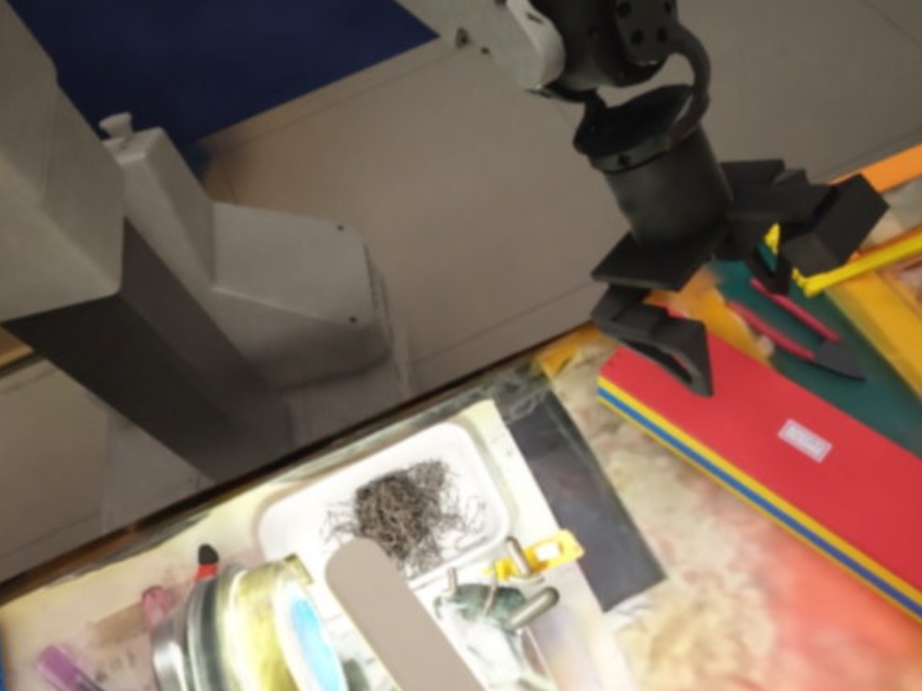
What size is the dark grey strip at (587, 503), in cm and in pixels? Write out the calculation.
Actual span ≈ 19.3 cm
Edge pixels: (520, 374), (636, 596)
Span in the image = √((636 − 520)² + (596 − 374)²) = 250 px
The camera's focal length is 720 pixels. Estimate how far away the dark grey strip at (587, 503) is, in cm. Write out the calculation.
Distance from the camera = focal length × actual span / span in the image = 720 × 19.3 / 250 = 55.6 cm
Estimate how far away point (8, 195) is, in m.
0.53
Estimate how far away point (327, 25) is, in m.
1.75
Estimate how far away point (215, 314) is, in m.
1.03
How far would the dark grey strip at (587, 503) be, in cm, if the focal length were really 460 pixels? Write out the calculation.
Distance from the camera = focal length × actual span / span in the image = 460 × 19.3 / 250 = 35.5 cm
